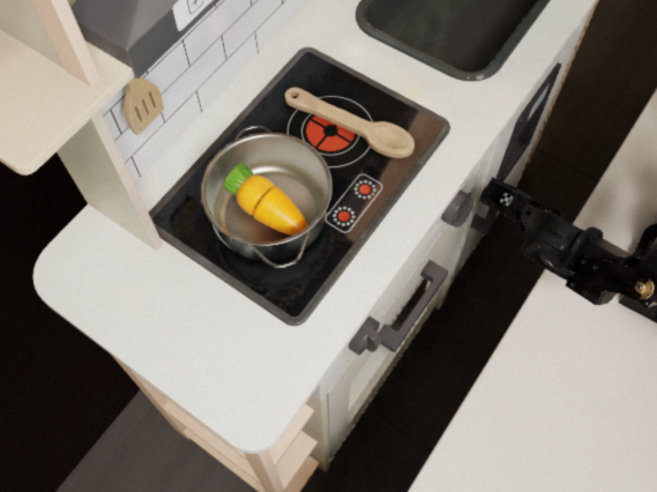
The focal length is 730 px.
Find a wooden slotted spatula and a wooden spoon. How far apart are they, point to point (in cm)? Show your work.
Wooden slotted spatula: pixel (144, 99), depth ~ 64.0 cm
Wooden spoon: pixel (386, 140), depth ~ 74.3 cm
Gap across the image ~ 22.4 cm
Depth gap = 74.3 - 64.0 = 10.3 cm
Distance = sqrt(gap across the image**2 + depth gap**2) = sqrt(22.4**2 + 10.3**2) = 24.7 cm
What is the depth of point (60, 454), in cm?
114.5
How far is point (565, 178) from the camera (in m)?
1.37
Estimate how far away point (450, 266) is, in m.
1.06
